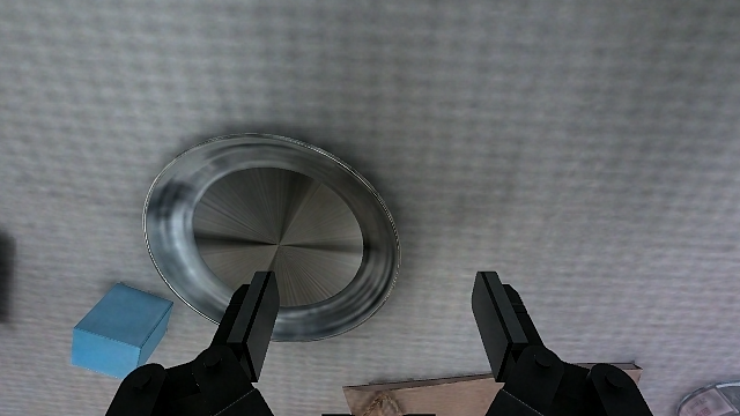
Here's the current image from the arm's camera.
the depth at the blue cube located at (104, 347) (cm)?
It's 19.3 cm away.
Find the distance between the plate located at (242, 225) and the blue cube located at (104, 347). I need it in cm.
My estimate is 10.2 cm.
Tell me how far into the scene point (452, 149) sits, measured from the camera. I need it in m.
0.167 m from the camera.
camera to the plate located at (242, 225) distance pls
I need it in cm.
Maybe 19.2 cm.
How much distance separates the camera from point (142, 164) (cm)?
Point (142, 164) sits about 17.7 cm away.
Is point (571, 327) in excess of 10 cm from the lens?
yes
